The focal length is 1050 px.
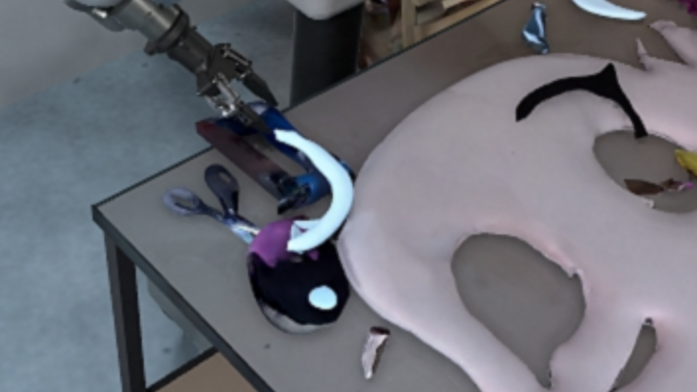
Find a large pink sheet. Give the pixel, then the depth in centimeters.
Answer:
(408, 184), 159.5 centimeters

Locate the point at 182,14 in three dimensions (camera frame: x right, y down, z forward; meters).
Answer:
(-0.220, -0.240, 1.418)

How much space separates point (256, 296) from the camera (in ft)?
4.688

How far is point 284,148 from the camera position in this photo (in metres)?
1.629

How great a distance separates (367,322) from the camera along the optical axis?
4.720 feet

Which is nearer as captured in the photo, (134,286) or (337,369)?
(337,369)

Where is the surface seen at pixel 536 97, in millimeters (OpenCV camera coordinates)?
(316, -166, 1760)

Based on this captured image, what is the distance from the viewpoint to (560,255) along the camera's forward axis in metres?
1.531

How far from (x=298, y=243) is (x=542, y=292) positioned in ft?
1.176

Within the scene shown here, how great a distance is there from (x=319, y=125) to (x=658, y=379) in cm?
66.6

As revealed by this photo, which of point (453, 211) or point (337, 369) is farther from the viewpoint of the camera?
point (453, 211)

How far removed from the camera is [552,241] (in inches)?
60.81

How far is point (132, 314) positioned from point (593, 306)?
2.395 feet

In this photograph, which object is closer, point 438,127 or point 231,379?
point 438,127

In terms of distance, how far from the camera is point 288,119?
67.24 inches

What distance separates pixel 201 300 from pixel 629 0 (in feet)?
3.574

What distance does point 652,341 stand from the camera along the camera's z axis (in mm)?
1457

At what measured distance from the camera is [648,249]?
155.4 cm
